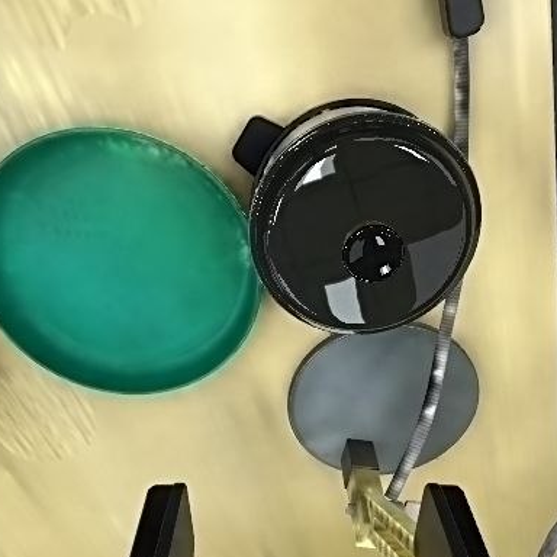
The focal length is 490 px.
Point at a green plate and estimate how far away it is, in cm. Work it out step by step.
Pixel: (167, 245)
Endpoints: (82, 127), (143, 394)
Size in pixels = √((143 - 82)² + (394 - 127)²) = 274 px
Actual size ≈ 18.5 cm
Distance from the camera = focal length × actual size / size in pixels = 490 × 18.5 / 274 = 33.1 cm
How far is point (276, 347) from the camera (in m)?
0.366
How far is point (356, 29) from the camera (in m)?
0.272
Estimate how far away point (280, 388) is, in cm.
38.4
